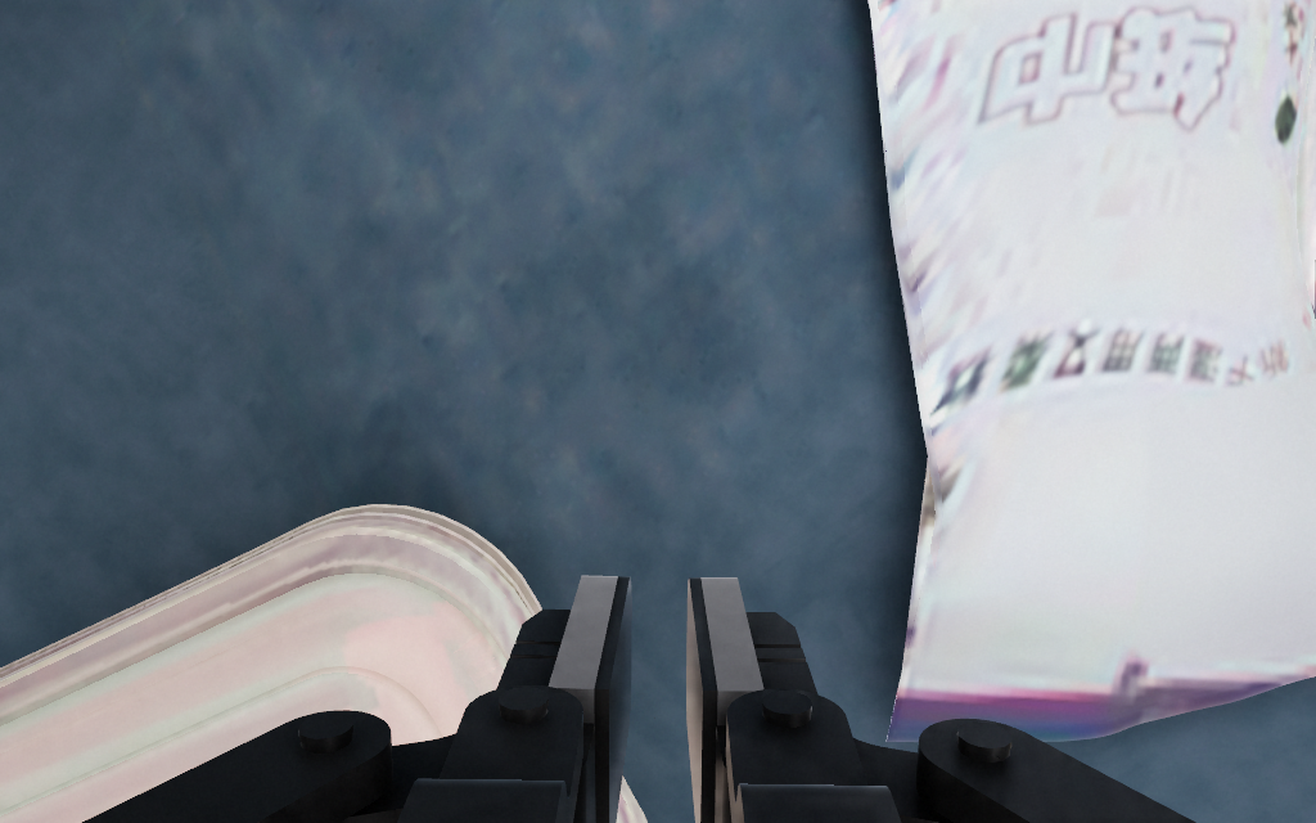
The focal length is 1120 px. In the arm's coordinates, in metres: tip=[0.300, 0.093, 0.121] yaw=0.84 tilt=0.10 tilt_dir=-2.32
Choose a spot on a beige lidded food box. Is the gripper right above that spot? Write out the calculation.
Beige lidded food box: at (444, 529)
Going straight down, the gripper lands at: (720, 423)
Offset right in the image ≈ -0.058 m
Offset up in the image ≈ -0.015 m
Image right, in the arm's axes = (cos(yaw), sin(yaw)) = (cos(0.84), sin(0.84)) = (0.667, 0.745)
Image up, in the arm's axes = (-sin(yaw), cos(yaw)) = (-0.745, 0.667)
Move = offset right × image right + offset up × image up = -0.058 × (0.667, 0.745) + (-0.015) × (-0.745, 0.667) = (-0.028, -0.053) m
Target = tip + move = (0.300, 0.093) + (-0.028, -0.053) = (0.272, 0.040) m
Distance to move = √((-0.028)² + (-0.053)²) = 0.060 m
Lined up (within 0.02 m)? 0.060 ≥ 0.02, so no
